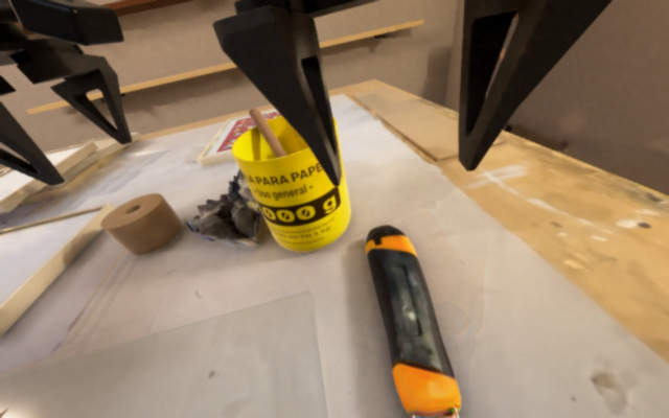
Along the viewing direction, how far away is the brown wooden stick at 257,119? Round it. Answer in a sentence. The range from the camera to the brown wooden stick at 257,119 is 23 cm.
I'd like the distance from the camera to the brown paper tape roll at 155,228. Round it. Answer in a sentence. Measured from the camera, the brown paper tape roll at 155,228 is 28 cm away.
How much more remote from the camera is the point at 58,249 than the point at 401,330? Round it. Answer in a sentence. Seen from the camera, the point at 58,249 lies further off than the point at 401,330 by about 16 cm.
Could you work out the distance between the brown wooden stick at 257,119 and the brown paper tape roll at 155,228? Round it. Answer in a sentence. The brown wooden stick at 257,119 and the brown paper tape roll at 155,228 are 19 cm apart.
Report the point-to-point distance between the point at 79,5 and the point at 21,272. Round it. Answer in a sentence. Taking depth into account, the point at 79,5 and the point at 21,272 are 33 cm apart.
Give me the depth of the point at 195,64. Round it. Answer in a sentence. The range from the camera to the point at 195,64 is 153 cm.
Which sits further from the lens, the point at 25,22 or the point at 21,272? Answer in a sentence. Comparing the point at 25,22 and the point at 21,272, the more distant object is the point at 21,272.
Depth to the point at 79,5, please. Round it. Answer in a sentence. The camera is separated from the point at 79,5 by 16 cm.
